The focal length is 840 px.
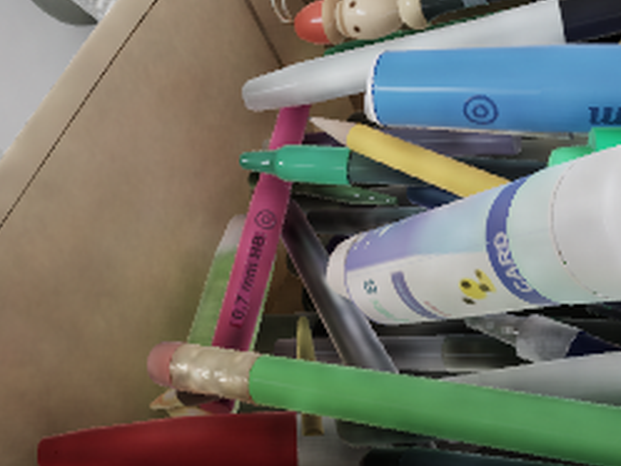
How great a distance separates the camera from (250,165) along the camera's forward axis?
0.212m

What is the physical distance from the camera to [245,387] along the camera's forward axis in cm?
15.3

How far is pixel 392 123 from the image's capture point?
0.616ft

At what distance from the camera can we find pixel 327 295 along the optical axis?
196mm

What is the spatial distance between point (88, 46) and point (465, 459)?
0.443 ft

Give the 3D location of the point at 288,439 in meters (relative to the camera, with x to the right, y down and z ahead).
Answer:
(-0.005, 0.042, 0.169)

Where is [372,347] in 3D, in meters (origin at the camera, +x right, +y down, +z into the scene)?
(0.013, 0.024, 0.180)

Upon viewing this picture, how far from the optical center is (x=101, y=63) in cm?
20.8

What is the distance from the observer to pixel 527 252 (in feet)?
0.418

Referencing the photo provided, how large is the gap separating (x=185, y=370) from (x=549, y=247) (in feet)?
0.245

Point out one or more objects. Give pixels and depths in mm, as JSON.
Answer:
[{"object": "glue stick", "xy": [465, 255], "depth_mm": 142}]

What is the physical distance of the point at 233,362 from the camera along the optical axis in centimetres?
15.7

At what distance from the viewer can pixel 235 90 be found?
252 mm

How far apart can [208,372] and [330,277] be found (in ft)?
0.147

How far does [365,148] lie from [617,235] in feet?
0.305
